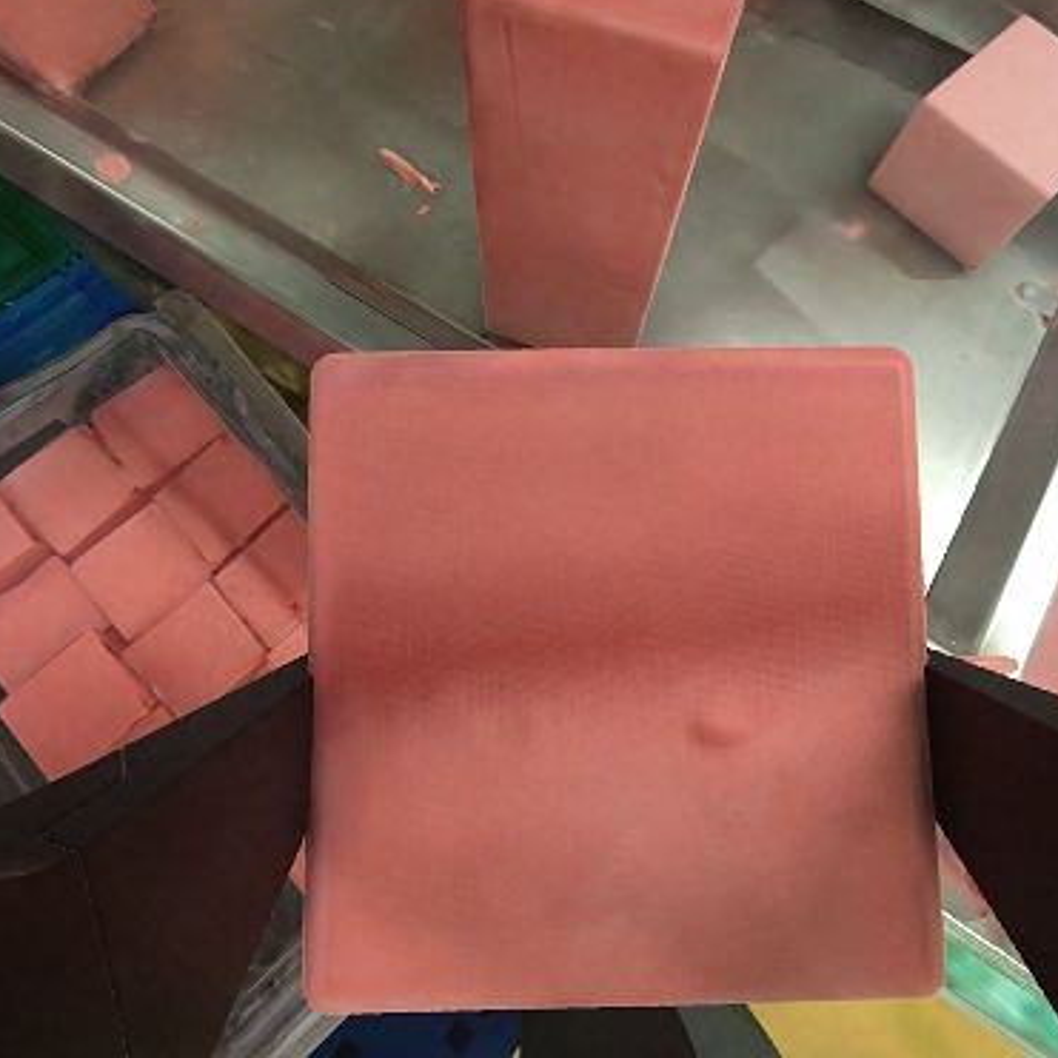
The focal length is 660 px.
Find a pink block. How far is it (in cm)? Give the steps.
Location: (580, 714)
Edges: (608, 348), (625, 1006)
Span in the image = √((625 − 608)² + (1006 − 348)²) = 658 px
Physical span ≈ 8.8 cm
Distance from the camera = focal length × physical span ÷ span in the image = 660 × 8.8 ÷ 658 = 8.8 cm
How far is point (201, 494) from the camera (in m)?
0.584
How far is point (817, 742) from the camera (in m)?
0.090
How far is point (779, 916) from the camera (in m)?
0.088
